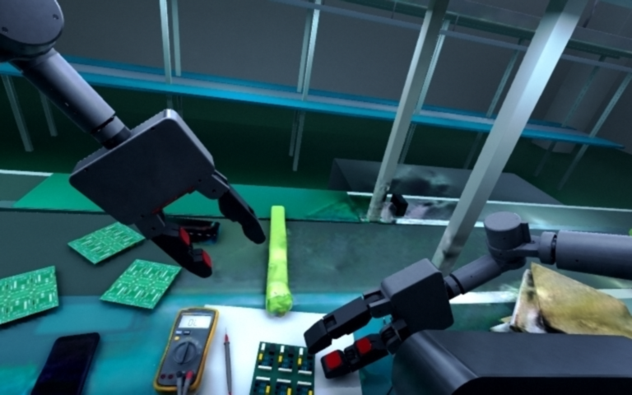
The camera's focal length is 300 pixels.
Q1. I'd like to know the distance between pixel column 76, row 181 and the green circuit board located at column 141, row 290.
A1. ~0.417 metres

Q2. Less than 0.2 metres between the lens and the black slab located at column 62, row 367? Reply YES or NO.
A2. NO

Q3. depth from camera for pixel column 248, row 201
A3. ~1.216 metres

